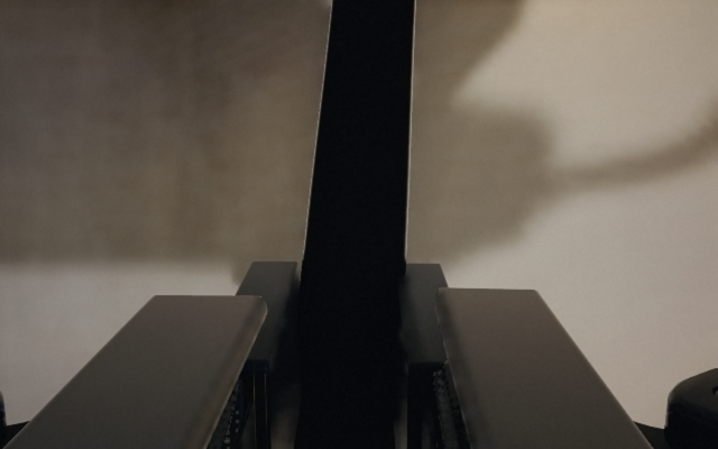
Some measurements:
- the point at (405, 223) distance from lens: 3.8 inches
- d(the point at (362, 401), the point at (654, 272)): 3.3 inches
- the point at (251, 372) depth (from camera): 2.8 inches
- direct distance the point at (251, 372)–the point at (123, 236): 3.7 inches
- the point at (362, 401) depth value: 4.4 inches
